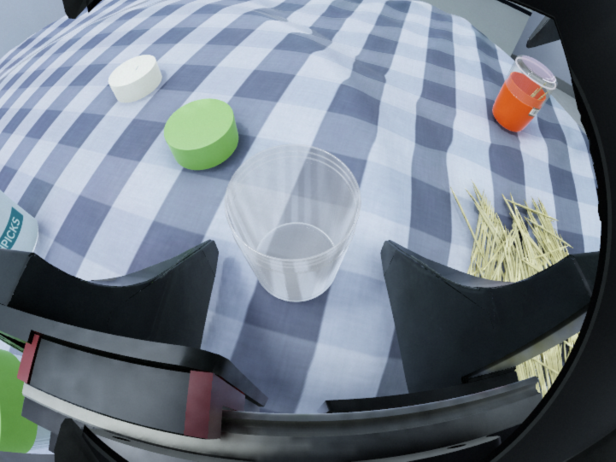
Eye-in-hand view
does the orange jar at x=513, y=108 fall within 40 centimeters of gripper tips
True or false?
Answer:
true
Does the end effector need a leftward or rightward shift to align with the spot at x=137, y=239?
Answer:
left
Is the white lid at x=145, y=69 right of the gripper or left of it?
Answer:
left
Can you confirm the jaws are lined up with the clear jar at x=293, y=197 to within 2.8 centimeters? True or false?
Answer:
true
